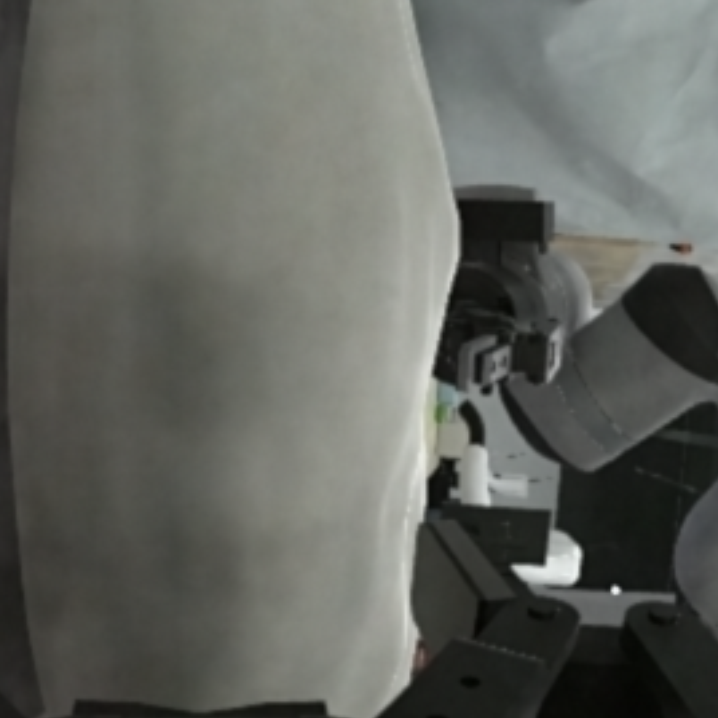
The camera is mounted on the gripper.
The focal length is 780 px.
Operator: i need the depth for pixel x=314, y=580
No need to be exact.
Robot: Somewhere near 17 cm.
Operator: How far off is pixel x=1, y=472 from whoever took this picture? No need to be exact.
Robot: About 19 cm from the camera.
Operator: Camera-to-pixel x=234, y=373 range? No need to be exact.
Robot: Looks like 14 cm.
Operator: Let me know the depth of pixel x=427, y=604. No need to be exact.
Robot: Pixel x=427, y=604 sits about 15 cm away.
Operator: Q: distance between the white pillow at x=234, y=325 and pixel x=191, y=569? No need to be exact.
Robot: About 5 cm apart.
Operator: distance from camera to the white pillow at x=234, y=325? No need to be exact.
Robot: About 14 cm from the camera.
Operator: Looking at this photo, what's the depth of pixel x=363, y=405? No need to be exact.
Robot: I'd estimate 17 cm.
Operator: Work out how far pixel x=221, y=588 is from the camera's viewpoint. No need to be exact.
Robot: The depth is 15 cm.
